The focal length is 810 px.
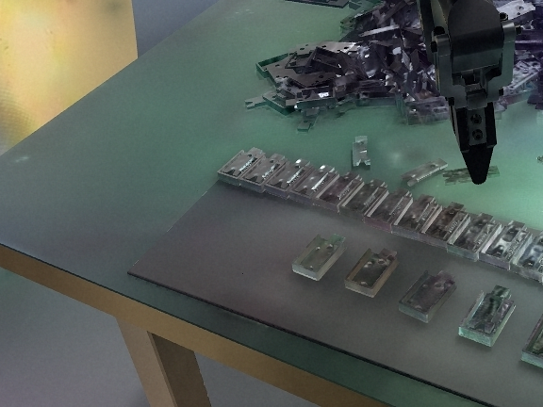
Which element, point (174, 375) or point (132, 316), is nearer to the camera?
point (132, 316)

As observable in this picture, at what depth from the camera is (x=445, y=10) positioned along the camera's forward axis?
38.1cm

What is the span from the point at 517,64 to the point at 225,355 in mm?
317

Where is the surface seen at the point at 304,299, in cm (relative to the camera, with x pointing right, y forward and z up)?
(1.9, 46.1, -5.4)

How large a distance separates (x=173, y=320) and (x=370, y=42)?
0.294 meters

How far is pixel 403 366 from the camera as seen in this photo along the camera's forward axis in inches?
16.25

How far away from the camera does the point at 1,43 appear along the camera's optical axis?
1536mm

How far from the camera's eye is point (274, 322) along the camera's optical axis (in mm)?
450

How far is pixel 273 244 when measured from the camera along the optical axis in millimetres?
501

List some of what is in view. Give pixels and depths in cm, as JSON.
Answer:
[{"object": "notched bar", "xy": [456, 174], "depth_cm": 47.8}, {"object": "finished housing", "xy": [472, 230], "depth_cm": 47.3}]

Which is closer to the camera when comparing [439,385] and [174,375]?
[439,385]

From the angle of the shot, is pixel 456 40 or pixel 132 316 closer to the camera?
pixel 456 40

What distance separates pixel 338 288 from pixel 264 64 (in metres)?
0.276

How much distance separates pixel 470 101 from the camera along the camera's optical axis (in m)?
0.415

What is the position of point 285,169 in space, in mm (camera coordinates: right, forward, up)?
(9, 552, 23)

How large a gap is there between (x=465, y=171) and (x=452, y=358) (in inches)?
4.73

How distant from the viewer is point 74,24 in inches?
65.18

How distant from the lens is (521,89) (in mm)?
594
